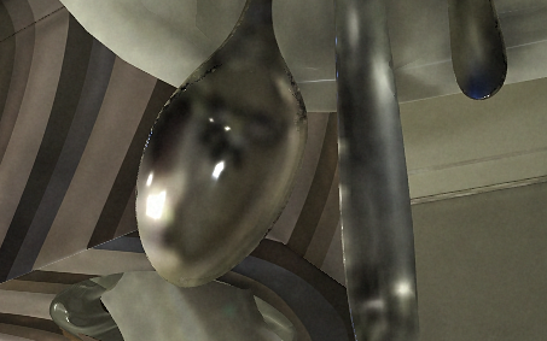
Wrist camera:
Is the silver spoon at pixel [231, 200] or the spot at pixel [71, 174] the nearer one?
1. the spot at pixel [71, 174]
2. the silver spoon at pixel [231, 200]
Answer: 2.
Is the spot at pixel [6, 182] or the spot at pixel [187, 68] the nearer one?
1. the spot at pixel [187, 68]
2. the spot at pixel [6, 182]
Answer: 1.
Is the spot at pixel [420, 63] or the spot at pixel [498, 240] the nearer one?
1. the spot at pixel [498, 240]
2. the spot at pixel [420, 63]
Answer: 2.
